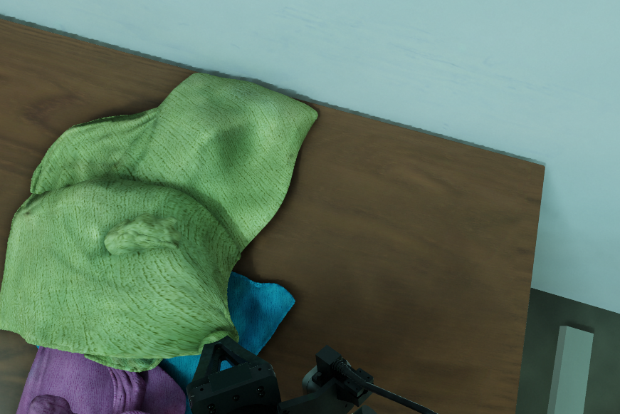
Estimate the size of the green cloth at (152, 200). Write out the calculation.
True size ≈ 29.9 cm
Edge pixels: (96, 361), (198, 72)
Size in pixels = √((198 - 96)² + (361 - 72)²) = 306 px
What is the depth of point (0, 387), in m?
0.541
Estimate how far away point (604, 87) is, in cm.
50.8
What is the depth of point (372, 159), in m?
0.652
